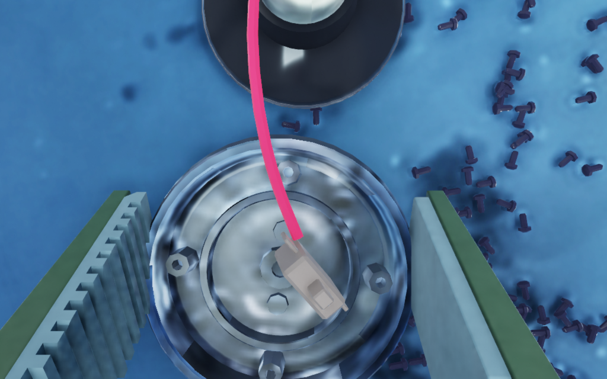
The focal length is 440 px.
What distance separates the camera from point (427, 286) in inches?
3.35

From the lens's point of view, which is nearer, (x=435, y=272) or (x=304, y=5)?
(x=435, y=272)

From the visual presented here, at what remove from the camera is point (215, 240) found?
0.344ft

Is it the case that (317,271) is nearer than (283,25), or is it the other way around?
(317,271)

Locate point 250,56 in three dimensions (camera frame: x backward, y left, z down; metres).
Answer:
(-0.075, 0.009, -0.023)

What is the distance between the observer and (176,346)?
0.099 meters

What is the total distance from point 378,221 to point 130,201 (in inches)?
2.22

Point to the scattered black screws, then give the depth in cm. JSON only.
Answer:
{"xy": [504, 90], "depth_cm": 13.9}

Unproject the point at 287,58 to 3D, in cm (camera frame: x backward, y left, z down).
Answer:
(-12.8, 0.5, -3.8)

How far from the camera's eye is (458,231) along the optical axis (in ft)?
0.271

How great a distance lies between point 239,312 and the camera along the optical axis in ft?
0.356

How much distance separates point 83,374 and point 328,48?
9.9 centimetres

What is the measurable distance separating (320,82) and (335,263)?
0.177 feet

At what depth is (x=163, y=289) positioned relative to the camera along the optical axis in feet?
0.340

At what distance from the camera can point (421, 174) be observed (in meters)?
0.142

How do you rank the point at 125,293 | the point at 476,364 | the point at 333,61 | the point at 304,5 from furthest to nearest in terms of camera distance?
the point at 333,61
the point at 304,5
the point at 125,293
the point at 476,364

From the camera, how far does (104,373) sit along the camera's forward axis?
7.6cm
